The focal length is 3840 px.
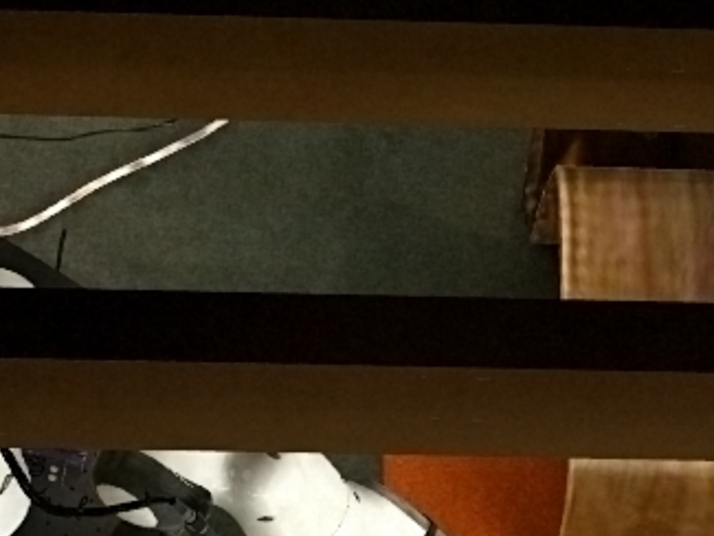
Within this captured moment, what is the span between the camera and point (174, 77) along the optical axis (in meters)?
2.342

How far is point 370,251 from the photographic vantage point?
17.456 ft

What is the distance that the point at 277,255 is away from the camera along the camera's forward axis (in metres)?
5.309

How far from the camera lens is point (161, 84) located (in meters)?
2.350

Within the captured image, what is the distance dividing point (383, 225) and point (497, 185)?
6.83 inches

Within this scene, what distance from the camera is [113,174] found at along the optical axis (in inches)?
209.82

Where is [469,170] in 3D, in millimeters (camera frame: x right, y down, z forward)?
(157, -137, 5381)

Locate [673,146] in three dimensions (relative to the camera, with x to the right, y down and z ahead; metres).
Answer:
(0.423, -0.163, 5.123)

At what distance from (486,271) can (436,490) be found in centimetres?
33.5

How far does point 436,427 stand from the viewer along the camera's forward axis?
2272 millimetres

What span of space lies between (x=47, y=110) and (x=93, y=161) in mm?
2970

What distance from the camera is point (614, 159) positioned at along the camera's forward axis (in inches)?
202.76

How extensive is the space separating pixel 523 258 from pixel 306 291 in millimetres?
308

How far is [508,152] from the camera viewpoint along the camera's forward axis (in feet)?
17.705

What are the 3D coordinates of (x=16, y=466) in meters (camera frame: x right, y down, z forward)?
(-0.335, 0.196, 3.790)

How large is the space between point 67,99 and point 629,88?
1.137 ft

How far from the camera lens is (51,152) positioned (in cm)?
534.9
